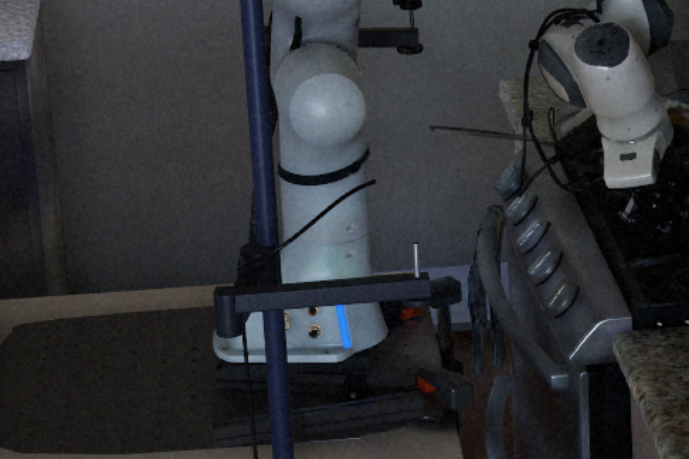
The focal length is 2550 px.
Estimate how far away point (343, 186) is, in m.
3.157
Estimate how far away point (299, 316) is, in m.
3.200
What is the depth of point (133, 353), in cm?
335.4
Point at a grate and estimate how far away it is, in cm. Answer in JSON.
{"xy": [621, 231], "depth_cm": 354.9}
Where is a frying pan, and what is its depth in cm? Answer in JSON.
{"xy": [448, 129], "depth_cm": 366.5}
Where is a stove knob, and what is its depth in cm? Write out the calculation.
Pixel: (549, 258)
Edge pixels: (532, 280), (559, 249)
Size in pixels = √((559 − 532)² + (280 − 249)²) = 41 px
Actual size ≈ 5.6 cm
Distance = focal length × actual size / size in pixels = 2550 × 5.6 / 41 = 348.3 cm
